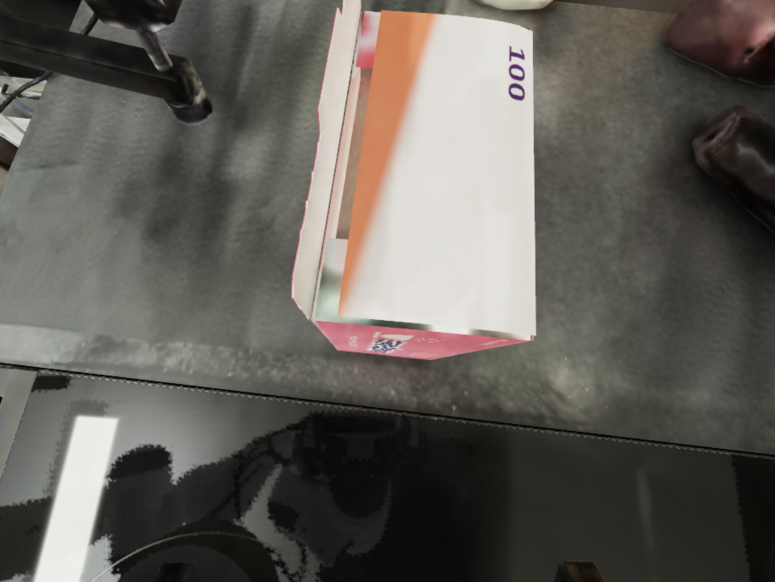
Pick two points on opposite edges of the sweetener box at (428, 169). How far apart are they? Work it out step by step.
Physical size ≈ 14.1 cm
Edge pixels: (408, 357), (445, 14)
Size in pixels = sqrt((445 - 408)^2 + (357 - 14)^2) = 345 px
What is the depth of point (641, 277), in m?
0.27
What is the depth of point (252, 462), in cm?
22.4
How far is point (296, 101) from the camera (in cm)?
30.4
